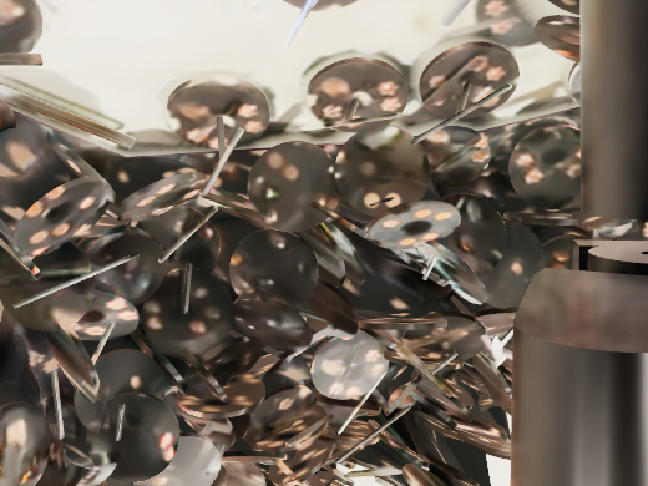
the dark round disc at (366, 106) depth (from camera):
21.1 centimeters.
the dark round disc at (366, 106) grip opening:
2.5 centimeters.
